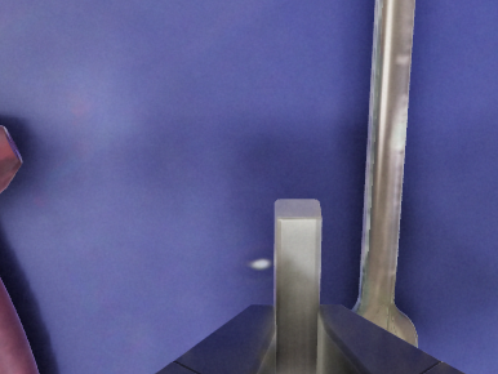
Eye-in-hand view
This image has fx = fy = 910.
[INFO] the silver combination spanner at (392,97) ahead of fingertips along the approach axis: 53 millimeters.
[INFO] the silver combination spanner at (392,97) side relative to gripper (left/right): Right.
